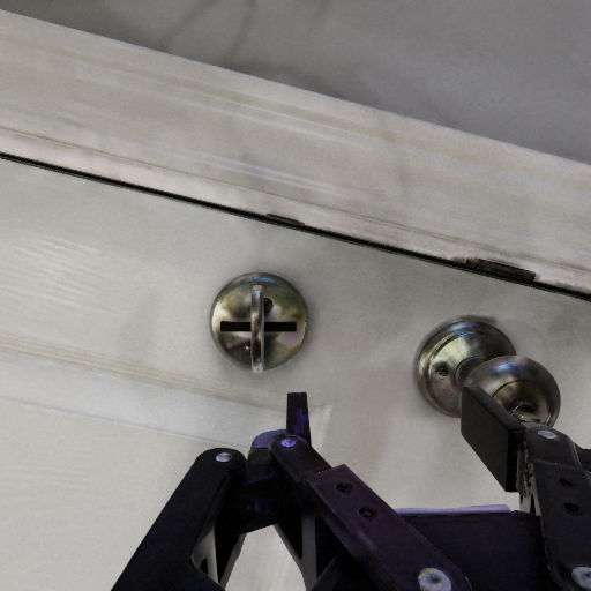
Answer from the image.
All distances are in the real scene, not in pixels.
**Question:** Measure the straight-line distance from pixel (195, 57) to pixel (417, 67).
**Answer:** 12.4 centimetres

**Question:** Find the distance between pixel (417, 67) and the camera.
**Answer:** 22.0 centimetres

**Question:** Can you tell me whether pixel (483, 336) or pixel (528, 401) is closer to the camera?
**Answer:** pixel (528, 401)

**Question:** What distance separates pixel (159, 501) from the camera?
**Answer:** 26.8 centimetres

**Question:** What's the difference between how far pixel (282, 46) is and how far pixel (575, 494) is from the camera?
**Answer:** 13.2 centimetres

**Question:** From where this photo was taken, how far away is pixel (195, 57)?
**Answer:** 21.6 centimetres

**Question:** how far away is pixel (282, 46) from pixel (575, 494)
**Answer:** 23.5 centimetres

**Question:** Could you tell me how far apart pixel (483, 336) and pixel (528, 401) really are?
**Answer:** 5.5 centimetres

